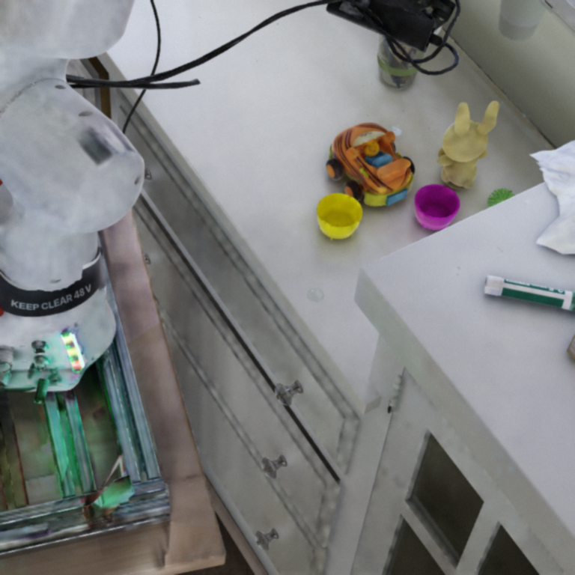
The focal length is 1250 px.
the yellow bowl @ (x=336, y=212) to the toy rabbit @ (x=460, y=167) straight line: 18 cm
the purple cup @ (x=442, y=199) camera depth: 165 cm
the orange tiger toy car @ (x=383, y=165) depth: 162 cm
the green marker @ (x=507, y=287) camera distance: 130 cm
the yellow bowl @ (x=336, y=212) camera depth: 163 cm
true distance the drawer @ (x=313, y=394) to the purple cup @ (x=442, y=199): 31 cm
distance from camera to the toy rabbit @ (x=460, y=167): 165 cm
